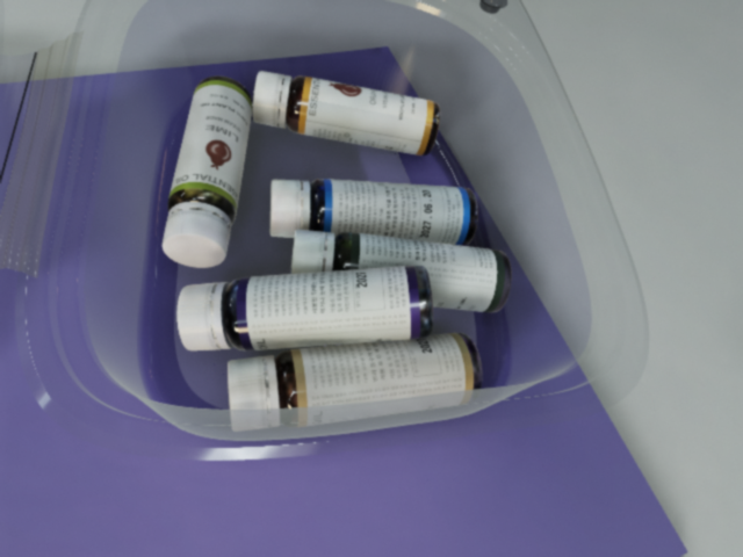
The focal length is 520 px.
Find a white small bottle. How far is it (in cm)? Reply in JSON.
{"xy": [289, 315], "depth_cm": 15.6}
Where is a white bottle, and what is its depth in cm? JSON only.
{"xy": [226, 140], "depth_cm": 19.2}
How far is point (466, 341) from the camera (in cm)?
16.7
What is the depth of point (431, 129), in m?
0.219
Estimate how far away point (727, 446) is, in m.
0.197
